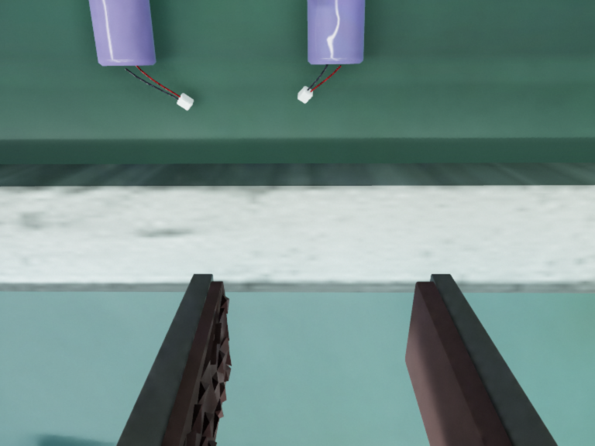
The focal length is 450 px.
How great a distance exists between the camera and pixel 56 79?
6.34 inches

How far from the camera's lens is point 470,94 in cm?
15.9

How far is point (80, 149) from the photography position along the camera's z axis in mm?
169

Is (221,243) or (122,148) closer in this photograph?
(221,243)

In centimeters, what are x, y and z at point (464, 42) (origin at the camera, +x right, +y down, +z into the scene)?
(5.7, -6.2, 15.4)

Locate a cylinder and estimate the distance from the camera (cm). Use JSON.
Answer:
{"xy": [119, 41], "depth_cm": 13.8}

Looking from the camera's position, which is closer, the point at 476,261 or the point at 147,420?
the point at 147,420

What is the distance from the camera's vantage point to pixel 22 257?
0.151 metres

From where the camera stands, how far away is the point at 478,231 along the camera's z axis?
0.472 ft

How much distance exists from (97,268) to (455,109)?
0.137m

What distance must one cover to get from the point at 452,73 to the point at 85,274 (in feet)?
0.474

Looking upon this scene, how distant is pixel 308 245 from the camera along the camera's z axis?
14.7cm

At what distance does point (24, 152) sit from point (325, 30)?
12.2 cm

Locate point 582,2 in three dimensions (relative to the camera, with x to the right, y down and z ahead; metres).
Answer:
(0.095, -0.073, 0.149)

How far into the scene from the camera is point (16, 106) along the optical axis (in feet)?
0.540

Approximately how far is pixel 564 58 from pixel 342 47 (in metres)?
0.080

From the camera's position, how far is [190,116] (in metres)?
0.164

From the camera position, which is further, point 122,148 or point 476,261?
point 122,148
